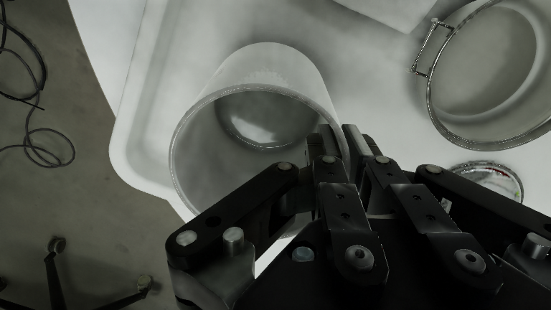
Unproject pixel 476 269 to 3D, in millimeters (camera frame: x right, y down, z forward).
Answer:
(45, 26, 70)

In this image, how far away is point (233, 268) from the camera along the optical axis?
0.09 meters

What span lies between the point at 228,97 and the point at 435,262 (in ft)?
0.56

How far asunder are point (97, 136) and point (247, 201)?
1159 mm

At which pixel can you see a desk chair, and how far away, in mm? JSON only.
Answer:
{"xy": [55, 244], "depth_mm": 1275}

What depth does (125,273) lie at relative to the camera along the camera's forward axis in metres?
1.40

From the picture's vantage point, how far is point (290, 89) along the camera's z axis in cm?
12.2

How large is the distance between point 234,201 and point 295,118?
0.13 m

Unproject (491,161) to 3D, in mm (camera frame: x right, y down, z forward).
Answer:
(180, 5, 260)

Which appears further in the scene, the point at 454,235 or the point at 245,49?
the point at 245,49

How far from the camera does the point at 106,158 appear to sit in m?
1.13

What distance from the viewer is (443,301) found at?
7.3 cm

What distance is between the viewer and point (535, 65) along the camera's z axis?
22.2 cm

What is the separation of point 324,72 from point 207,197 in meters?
0.13

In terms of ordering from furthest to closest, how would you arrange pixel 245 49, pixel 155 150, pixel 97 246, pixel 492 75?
pixel 97 246, pixel 155 150, pixel 492 75, pixel 245 49

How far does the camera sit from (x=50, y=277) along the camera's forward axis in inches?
49.69

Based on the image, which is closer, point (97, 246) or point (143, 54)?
point (143, 54)

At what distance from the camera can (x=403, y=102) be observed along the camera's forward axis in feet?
0.78
